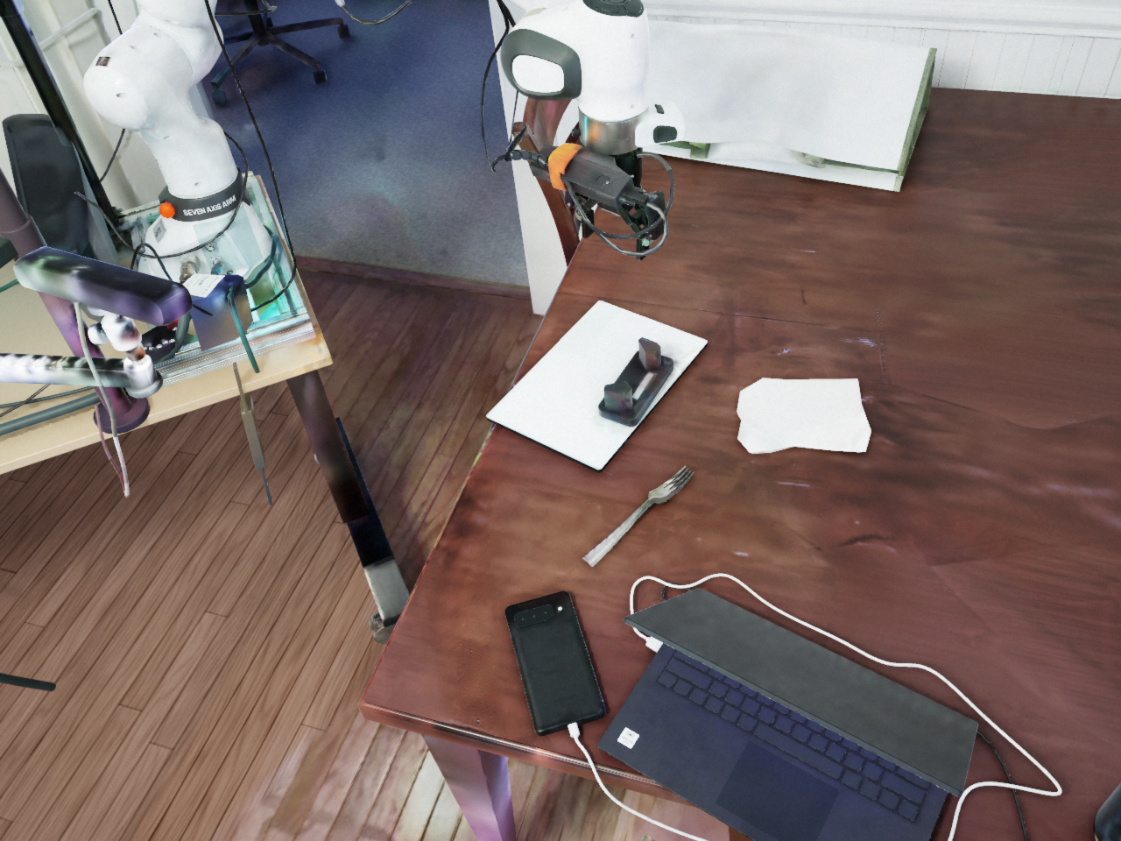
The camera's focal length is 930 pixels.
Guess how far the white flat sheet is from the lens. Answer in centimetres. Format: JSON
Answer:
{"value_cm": 131.7}
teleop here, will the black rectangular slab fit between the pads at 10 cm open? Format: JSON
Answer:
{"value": true}
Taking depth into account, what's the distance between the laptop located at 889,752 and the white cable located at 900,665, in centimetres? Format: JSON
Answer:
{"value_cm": 22.5}
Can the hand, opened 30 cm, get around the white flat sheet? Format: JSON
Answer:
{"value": true}
